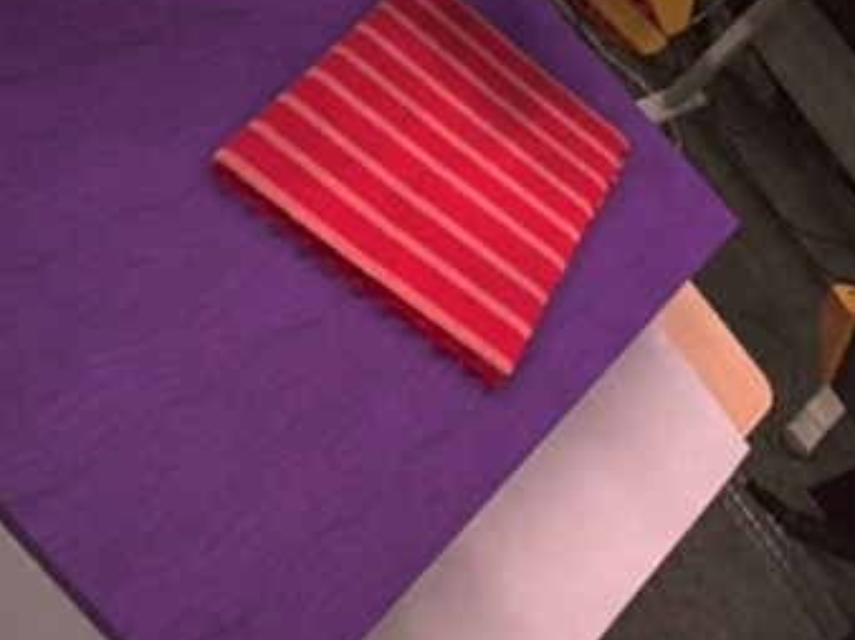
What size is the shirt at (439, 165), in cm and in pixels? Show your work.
Real span ≈ 17.0 cm
Opposite edges: (311, 65), (566, 264)
Apparent span = √((566 - 311)² + (264 - 65)²) = 323 px
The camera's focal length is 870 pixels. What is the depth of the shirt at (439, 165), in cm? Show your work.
Depth = focal length · real span / apparent span = 870 · 17.0 / 323 = 45.8 cm
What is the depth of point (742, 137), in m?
2.16
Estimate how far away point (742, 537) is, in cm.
154.9
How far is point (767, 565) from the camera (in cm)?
154.1
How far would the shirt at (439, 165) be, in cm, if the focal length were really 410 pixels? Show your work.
Depth = focal length · real span / apparent span = 410 · 17.0 / 323 = 21.6 cm
